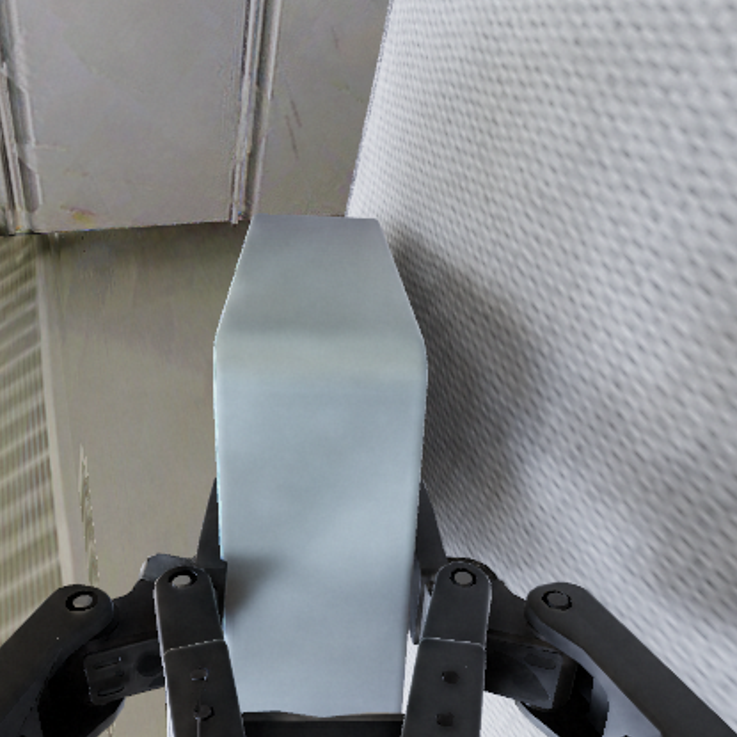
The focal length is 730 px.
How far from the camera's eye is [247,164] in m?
1.039

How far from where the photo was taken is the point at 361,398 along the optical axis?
0.141 m

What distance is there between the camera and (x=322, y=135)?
1034mm

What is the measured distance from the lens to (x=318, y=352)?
0.140m

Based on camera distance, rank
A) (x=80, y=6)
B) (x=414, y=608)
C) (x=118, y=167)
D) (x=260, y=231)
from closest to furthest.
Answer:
(x=414, y=608) < (x=260, y=231) < (x=80, y=6) < (x=118, y=167)

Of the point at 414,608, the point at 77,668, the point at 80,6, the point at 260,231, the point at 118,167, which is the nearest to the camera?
the point at 77,668

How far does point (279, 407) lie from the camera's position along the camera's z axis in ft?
0.460

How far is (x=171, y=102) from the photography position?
2.993 ft

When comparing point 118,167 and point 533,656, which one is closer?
point 533,656

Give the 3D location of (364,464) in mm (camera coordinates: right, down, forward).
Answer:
(-1, 19, 146)

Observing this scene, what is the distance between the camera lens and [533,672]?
14.1 centimetres

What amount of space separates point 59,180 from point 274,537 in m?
0.910

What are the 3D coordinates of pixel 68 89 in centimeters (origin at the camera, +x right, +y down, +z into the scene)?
(-36.3, -33.8, 85.3)

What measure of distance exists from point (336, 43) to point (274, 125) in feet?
0.433

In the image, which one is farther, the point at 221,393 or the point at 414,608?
the point at 414,608

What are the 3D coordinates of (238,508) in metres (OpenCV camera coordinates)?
(-0.027, 0.029, 0.148)

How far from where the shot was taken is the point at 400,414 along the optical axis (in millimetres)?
143

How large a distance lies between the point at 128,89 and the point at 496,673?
2.955ft

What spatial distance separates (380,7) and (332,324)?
2.991 ft

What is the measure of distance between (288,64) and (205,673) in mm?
941

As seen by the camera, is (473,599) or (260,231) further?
(260,231)

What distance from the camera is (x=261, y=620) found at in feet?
0.522

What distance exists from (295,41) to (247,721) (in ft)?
3.081
